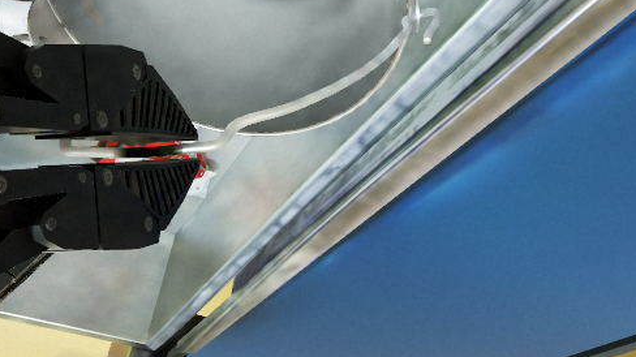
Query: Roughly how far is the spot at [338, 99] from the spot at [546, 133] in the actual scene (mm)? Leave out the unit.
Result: 160
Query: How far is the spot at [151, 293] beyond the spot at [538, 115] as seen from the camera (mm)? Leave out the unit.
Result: 541
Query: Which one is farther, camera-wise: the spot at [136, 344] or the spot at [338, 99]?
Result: spot at [136, 344]
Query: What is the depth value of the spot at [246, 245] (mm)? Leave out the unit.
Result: 553
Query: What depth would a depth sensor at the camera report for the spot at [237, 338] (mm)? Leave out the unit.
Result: 653
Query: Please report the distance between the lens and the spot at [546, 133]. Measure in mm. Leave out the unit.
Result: 331
